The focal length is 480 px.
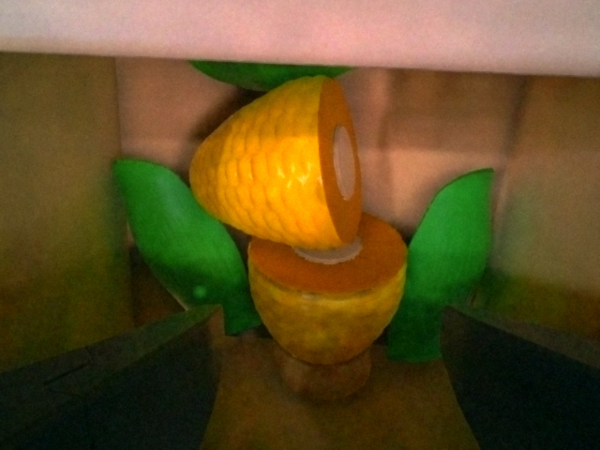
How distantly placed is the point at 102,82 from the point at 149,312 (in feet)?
0.222

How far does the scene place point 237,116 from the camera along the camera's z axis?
105 millimetres

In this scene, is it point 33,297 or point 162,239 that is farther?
point 162,239

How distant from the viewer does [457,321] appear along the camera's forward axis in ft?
0.293

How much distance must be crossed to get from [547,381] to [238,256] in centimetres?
7.7

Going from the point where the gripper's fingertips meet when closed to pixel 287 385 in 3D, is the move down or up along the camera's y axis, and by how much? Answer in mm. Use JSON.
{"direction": "down", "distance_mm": 23}

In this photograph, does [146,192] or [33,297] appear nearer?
[33,297]

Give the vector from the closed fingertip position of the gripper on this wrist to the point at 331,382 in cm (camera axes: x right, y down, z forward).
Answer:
(0.1, 2.0, 2.0)

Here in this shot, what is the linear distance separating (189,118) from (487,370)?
0.295 feet

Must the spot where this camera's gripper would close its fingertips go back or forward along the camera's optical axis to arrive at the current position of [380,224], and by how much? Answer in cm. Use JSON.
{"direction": "forward", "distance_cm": 2.2}

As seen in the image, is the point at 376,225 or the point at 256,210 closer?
the point at 256,210

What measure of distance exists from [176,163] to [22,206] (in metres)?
0.050

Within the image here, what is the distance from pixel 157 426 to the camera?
2.49 inches

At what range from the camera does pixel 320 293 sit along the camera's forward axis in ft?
0.326

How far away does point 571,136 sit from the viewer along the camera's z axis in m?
0.099

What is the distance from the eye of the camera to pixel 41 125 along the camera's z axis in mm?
87

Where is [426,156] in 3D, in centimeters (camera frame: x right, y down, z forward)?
(3.3, -1.8, 12.7)

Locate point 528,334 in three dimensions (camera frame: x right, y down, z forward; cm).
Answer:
(3.4, 1.6, 7.1)

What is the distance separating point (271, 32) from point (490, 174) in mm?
103

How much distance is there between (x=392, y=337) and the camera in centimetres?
12.9

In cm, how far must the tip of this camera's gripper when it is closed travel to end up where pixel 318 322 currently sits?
0.4

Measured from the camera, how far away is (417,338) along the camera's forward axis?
0.128 m

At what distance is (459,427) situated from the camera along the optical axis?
0.391 feet

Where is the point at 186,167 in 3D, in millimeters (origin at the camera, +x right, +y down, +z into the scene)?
(-30, -15, 129)

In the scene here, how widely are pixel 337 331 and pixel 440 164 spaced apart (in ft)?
0.177
